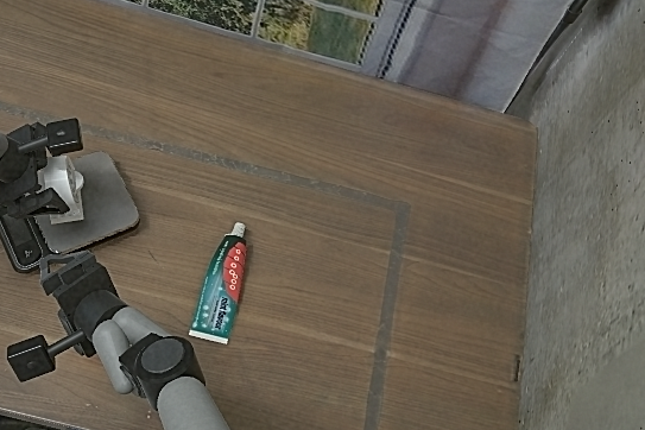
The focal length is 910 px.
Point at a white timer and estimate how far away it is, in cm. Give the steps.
Pixel: (61, 182)
Opposite edges: (60, 155), (70, 222)
Span in the image = sqrt((70 - 60)^2 + (222 - 155)^2) = 68 px
Real span: about 10.1 cm
Distance from the camera = focal length * real span / span in the image = 910 * 10.1 / 68 = 135.2 cm
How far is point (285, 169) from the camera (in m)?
1.555
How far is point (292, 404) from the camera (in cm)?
134.6
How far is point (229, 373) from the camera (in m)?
1.349
